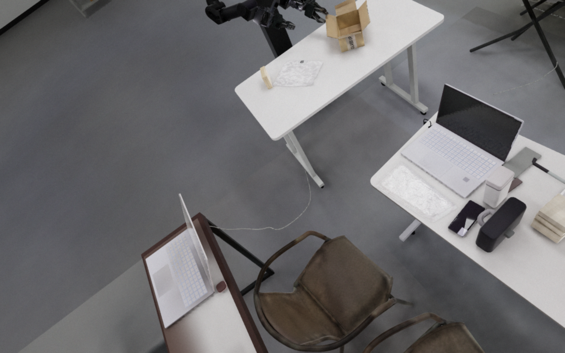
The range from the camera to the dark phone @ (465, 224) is 1.39 meters.
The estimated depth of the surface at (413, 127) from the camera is 2.54 meters.
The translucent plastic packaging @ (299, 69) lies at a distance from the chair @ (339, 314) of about 1.42 meters.
